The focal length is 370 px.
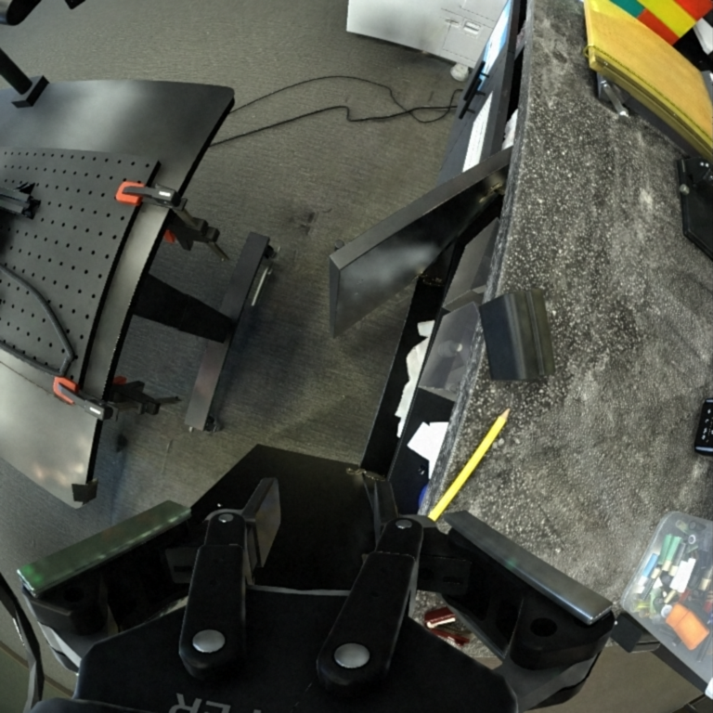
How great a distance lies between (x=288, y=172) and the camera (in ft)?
3.878

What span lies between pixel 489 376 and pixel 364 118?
1.284 m

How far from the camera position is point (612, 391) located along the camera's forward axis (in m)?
0.333

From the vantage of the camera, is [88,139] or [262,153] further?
[262,153]

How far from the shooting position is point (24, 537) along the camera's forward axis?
1.023 m

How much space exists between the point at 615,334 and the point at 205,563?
1.392ft

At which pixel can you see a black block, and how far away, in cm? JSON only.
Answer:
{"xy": [525, 319], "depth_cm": 26.6}

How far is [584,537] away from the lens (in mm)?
323

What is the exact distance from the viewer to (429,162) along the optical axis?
122.2 centimetres

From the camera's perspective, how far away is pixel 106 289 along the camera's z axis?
14.38 inches

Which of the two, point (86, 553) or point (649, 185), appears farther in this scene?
point (649, 185)

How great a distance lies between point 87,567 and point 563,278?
0.414m

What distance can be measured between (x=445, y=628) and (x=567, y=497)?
188 millimetres

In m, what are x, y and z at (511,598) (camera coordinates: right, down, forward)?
(0.038, 0.059, 0.071)

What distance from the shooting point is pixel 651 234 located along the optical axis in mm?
350

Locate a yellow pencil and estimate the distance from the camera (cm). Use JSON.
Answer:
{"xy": [479, 452], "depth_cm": 31.1}

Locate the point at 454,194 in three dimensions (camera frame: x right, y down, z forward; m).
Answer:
(0.109, -0.180, 0.370)

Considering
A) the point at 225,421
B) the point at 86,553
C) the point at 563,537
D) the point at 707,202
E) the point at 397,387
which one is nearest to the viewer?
the point at 86,553

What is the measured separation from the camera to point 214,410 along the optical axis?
3.695 ft
